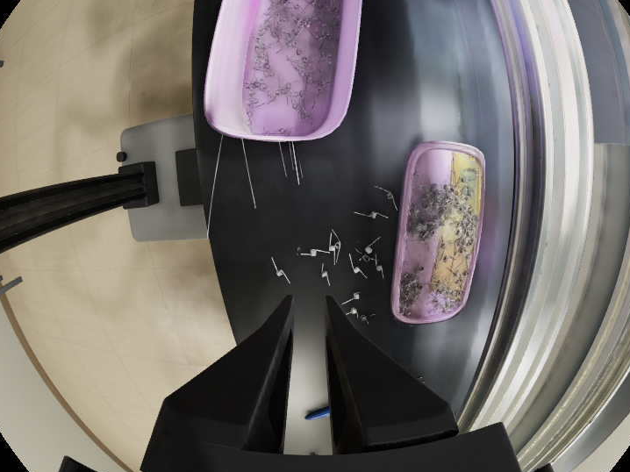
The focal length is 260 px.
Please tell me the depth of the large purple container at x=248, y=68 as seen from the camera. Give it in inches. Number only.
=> 5.6
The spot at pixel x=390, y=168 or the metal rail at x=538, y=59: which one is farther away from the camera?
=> spot at pixel x=390, y=168
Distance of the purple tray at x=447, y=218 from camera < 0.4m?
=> Yes.
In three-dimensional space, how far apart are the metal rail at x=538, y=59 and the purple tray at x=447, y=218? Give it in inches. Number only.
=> 5.1
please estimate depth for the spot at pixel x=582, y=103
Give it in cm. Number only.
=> 5.7
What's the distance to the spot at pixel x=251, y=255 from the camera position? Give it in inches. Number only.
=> 7.3
